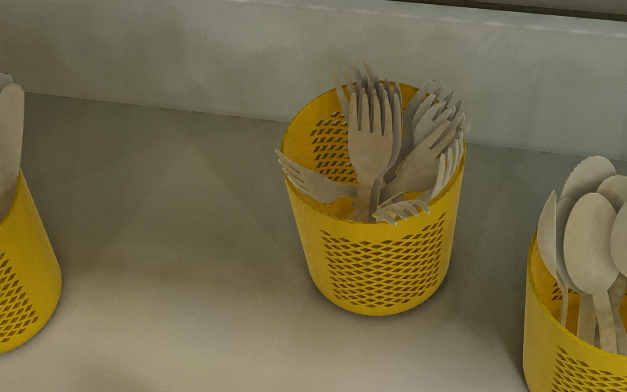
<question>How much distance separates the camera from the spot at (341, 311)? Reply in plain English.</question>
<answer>The camera is 23.5 inches from the spot at (341, 311).</answer>
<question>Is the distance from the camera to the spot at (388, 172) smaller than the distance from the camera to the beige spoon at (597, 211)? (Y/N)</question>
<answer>N.</answer>
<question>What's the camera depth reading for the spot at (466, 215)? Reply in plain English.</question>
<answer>Around 24.8 inches.</answer>
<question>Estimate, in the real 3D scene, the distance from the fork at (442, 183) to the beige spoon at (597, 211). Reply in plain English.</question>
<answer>Around 2.9 inches.</answer>
